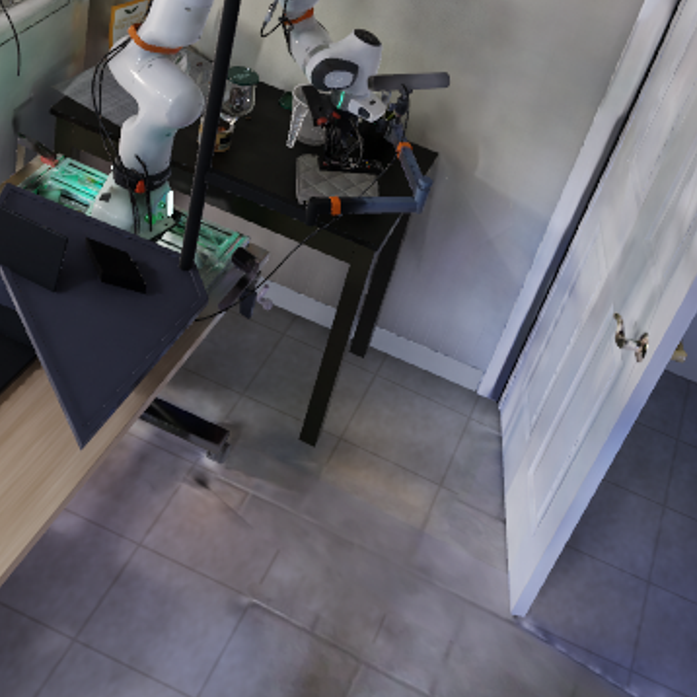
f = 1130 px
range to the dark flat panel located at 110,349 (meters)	2.06
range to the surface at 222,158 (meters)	2.82
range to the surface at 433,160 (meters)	3.04
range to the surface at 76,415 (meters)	1.92
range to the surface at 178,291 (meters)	2.22
